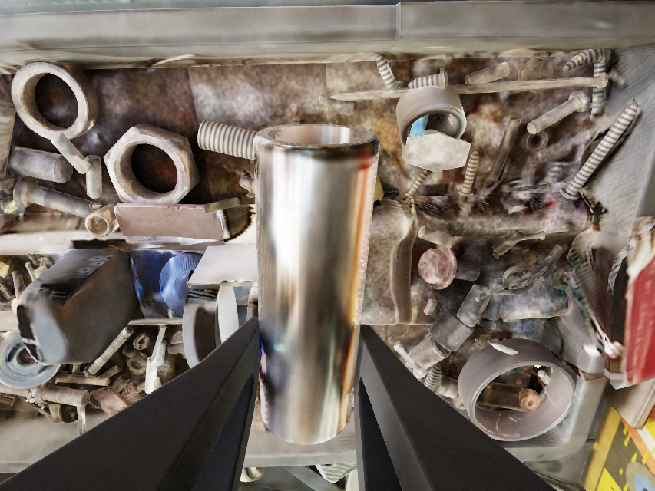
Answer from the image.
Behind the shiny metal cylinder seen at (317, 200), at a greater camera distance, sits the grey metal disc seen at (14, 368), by 136 millimeters.
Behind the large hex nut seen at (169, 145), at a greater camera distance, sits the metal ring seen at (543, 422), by 55 millimeters.
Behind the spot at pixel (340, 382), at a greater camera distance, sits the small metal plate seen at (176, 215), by 79 millimeters.
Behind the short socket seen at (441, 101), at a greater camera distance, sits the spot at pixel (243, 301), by 53 millimeters.
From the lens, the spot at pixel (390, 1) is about 173 millimeters away.
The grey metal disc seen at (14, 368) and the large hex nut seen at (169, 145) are 156 millimeters apart.
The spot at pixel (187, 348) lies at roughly 156 millimeters from the camera.
